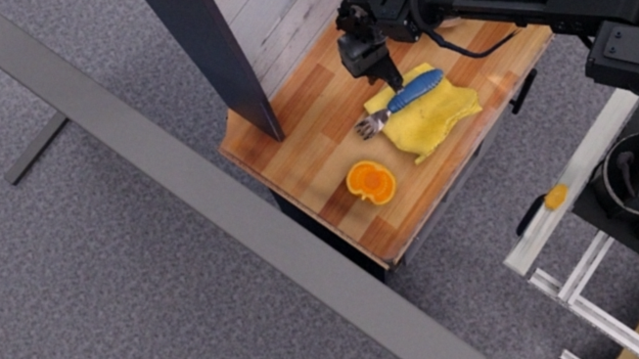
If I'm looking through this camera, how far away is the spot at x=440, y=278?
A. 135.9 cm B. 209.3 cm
A
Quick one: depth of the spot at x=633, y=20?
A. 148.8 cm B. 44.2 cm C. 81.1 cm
B
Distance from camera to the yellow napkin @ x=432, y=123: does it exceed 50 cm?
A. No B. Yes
B
